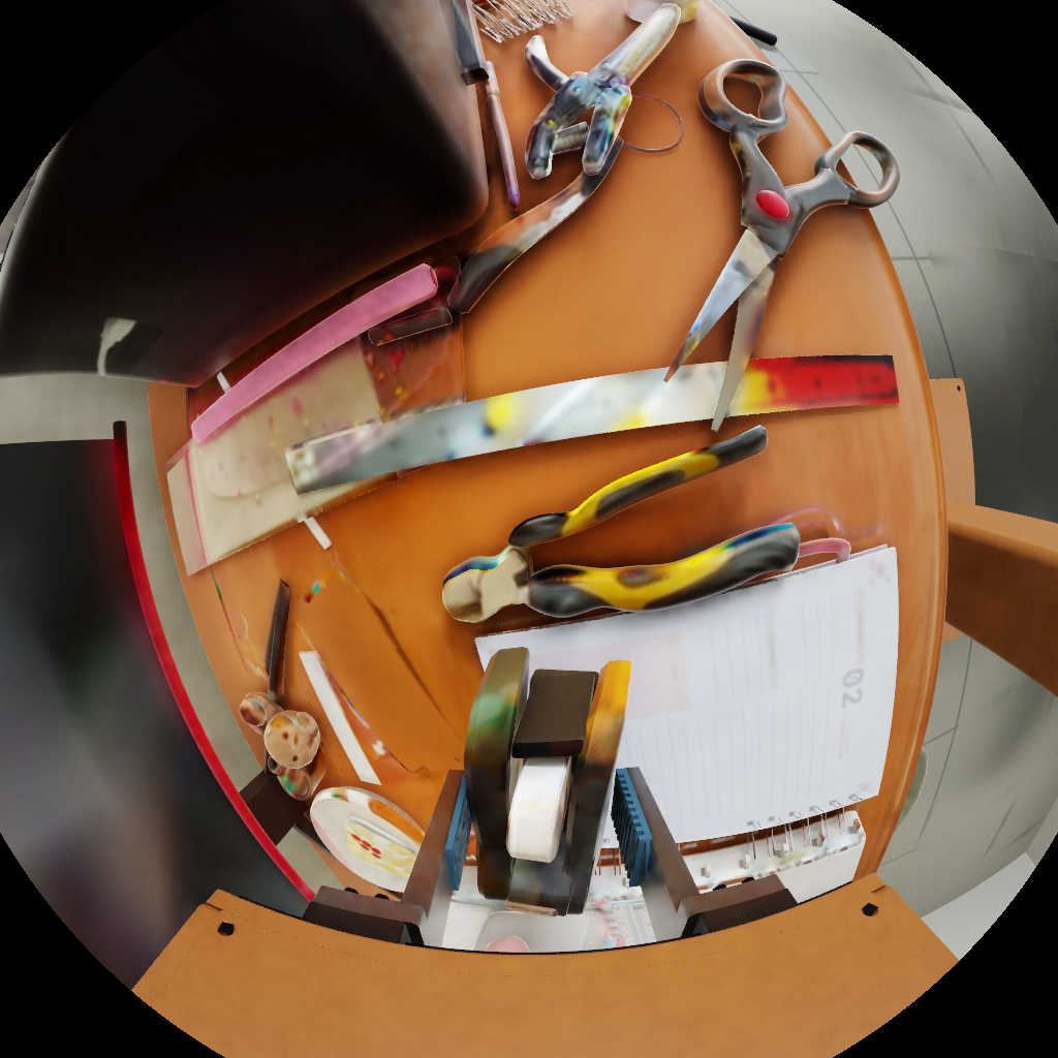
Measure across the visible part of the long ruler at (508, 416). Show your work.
Real size ~ 2.5 cm
Edge pixels: (504, 394), (514, 448)
Size in pixels = sqrt((514 - 504)**2 + (448 - 394)**2) = 55 px
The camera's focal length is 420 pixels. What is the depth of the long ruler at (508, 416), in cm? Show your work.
Depth = focal length * real size / size in pixels = 420 * 2.5 / 55 = 19.1 cm
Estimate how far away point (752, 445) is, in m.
0.150
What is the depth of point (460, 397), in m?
0.185
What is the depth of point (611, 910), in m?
0.194
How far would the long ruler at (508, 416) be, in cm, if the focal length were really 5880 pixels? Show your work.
Depth = focal length * real size / size in pixels = 5880 * 2.5 / 55 = 267.3 cm
